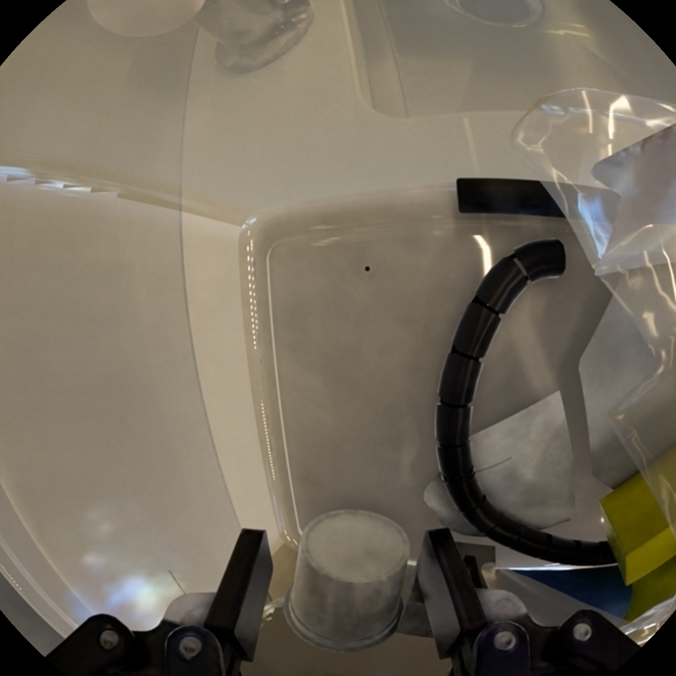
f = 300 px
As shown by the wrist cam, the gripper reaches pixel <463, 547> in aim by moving down.
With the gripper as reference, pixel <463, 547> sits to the right.
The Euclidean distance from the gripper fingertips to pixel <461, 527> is 4 cm.
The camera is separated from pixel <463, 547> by 9 cm.
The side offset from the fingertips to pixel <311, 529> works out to 1 cm to the left.
